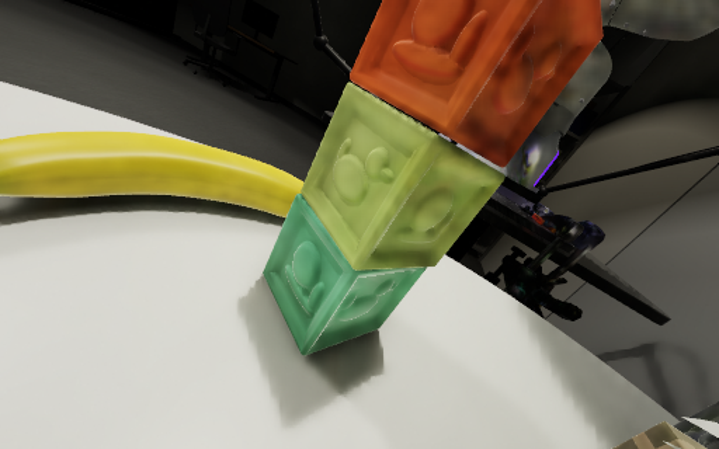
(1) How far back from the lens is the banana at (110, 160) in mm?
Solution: 125
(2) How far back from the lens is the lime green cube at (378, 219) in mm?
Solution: 89
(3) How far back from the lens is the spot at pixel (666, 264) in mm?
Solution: 1105
